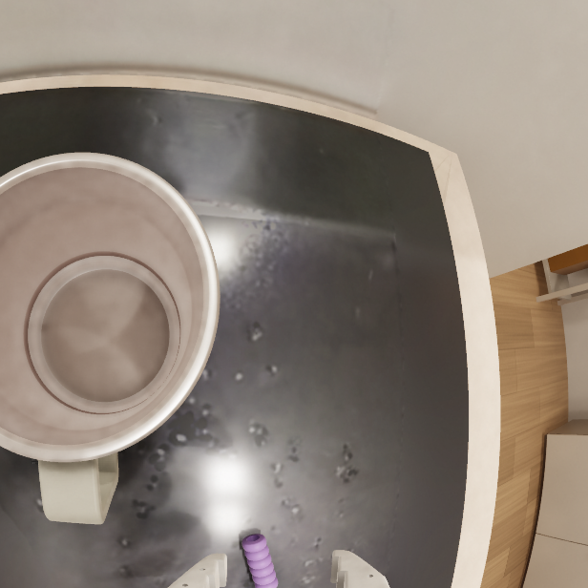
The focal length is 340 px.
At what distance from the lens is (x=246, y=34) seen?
0.617 feet

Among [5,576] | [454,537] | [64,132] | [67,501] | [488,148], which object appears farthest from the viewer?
[488,148]

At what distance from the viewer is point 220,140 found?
0.216 meters

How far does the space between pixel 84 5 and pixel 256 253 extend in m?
0.206

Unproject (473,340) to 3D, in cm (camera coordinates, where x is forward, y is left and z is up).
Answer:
(26.7, -15.7, -3.7)

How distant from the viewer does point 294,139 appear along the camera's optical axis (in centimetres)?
24.0

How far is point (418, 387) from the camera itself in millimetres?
230

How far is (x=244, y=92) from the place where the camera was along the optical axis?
0.778 feet

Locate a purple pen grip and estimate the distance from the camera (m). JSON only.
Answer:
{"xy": [261, 579], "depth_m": 0.144}

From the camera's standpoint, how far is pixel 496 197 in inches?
16.36

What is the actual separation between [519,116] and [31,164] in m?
0.378

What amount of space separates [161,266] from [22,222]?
6.3 cm

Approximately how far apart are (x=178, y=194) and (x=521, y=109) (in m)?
0.334

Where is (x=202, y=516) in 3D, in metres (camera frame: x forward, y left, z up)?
(0.154, 0.047, -0.122)

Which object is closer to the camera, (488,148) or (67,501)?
(67,501)

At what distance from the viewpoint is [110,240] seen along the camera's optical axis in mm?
133

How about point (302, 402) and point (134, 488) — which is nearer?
point (134, 488)

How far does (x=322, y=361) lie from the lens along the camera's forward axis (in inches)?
8.05
